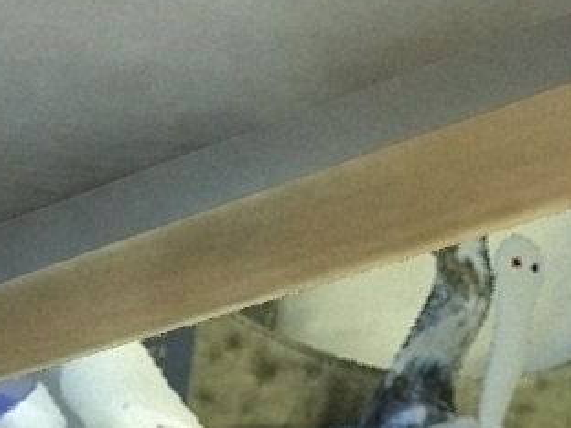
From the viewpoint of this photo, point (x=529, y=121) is 88.4 cm away.
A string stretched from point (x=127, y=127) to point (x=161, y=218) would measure 3.4 cm.
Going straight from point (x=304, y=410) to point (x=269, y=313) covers 13.4 cm.
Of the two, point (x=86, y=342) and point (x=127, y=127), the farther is point (x=86, y=342).
